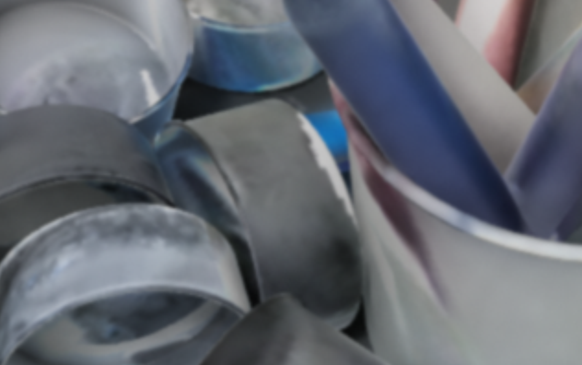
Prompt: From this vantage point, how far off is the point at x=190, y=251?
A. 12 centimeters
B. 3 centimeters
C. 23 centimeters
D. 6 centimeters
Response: C

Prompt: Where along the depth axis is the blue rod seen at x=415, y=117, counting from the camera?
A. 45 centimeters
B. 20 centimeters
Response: B

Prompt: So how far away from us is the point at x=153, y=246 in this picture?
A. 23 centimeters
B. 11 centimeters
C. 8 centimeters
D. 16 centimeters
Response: A

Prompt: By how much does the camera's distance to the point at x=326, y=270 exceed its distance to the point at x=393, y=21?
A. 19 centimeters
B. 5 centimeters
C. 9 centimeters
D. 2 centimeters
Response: B

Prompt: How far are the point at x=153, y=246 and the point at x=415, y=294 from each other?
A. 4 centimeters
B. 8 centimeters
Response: A

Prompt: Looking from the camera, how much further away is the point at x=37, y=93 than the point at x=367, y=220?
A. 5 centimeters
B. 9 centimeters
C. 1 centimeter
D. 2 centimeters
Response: A

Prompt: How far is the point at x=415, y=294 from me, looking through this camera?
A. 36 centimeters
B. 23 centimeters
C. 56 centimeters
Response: B

